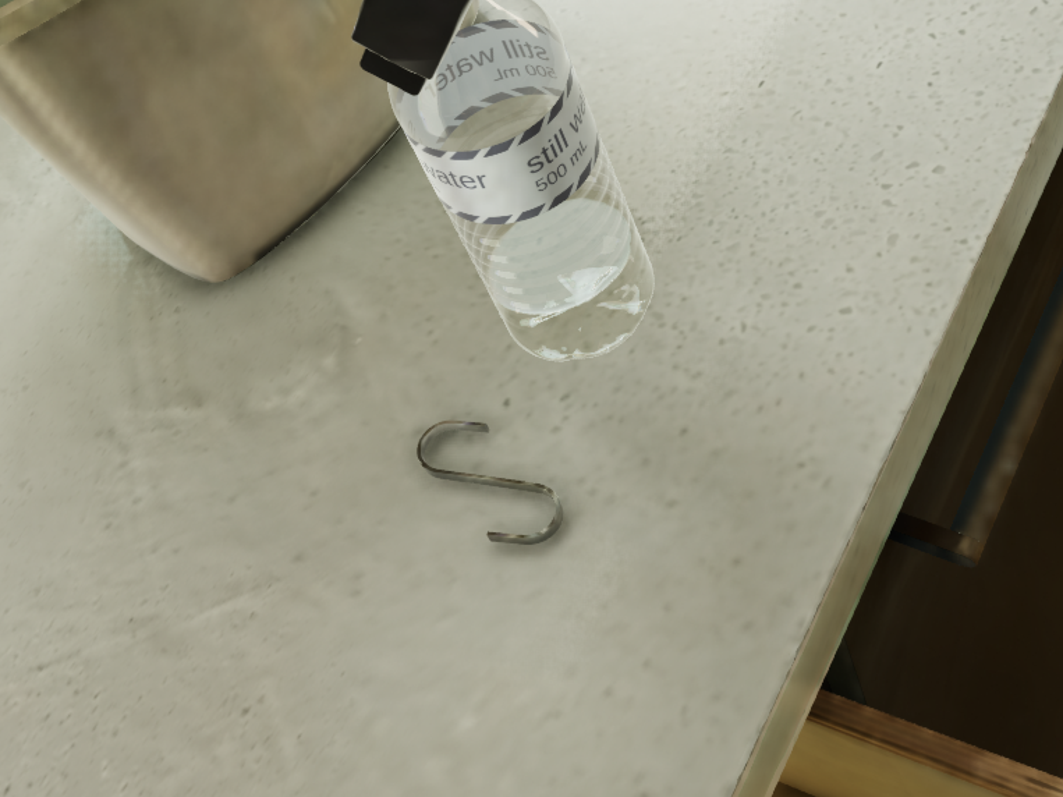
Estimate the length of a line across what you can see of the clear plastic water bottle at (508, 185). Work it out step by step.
Physical size ≈ 6.1 cm
Endpoints: (449, 217), (600, 138)
Apparent size = √((600 - 449)² + (217 - 138)²) = 170 px
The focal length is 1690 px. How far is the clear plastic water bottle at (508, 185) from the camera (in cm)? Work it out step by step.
Depth = focal length × physical size / apparent size = 1690 × 6.1 / 170 = 60.6 cm
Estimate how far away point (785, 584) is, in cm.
57.9
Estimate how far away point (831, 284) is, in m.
0.65
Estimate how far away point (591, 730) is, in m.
0.57
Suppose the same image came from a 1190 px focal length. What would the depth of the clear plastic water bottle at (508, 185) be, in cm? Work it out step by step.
Depth = focal length × physical size / apparent size = 1190 × 6.1 / 170 = 42.7 cm
